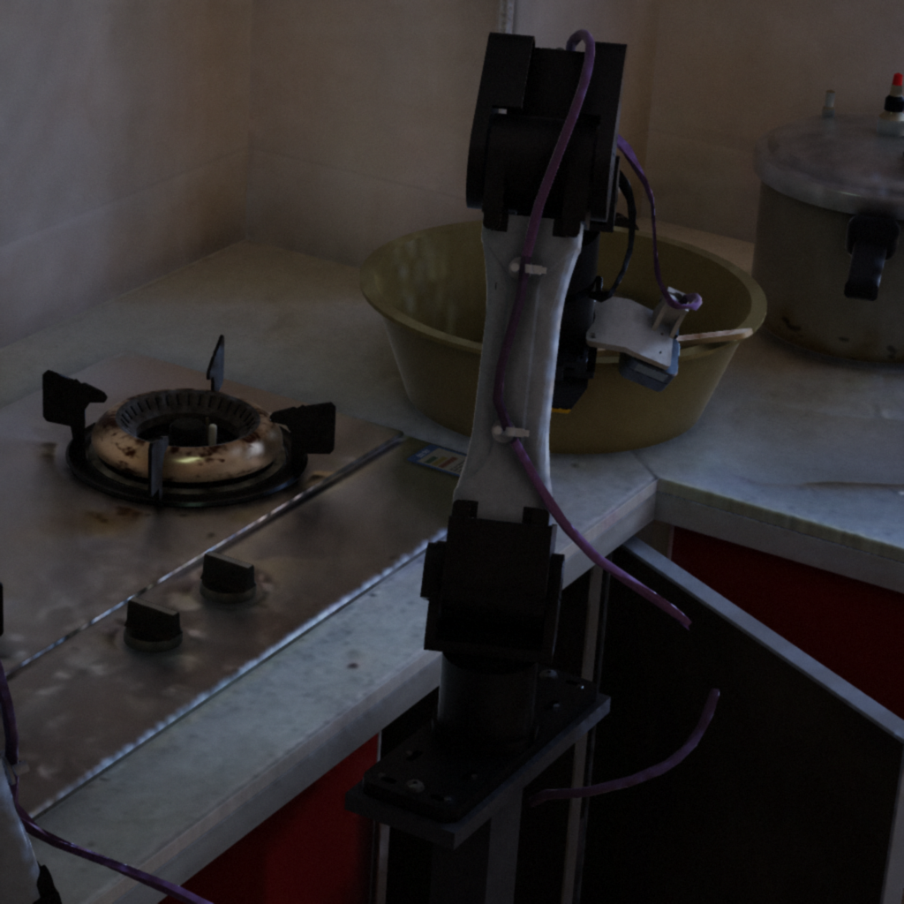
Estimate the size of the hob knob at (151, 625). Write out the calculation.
Real span ≈ 4.1 cm
Endpoints: (125, 622), (182, 630)
Span in the image = sqrt((182 - 125)^2 + (630 - 622)^2) = 58 px
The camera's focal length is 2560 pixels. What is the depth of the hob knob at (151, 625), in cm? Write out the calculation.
Depth = focal length * real span / span in the image = 2560 * 4.1 / 58 = 181.0 cm
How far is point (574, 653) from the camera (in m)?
2.154
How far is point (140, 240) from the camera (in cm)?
240.7
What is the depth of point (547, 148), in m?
1.617
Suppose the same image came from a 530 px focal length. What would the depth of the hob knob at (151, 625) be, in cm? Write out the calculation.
Depth = focal length * real span / span in the image = 530 * 4.1 / 58 = 37.5 cm
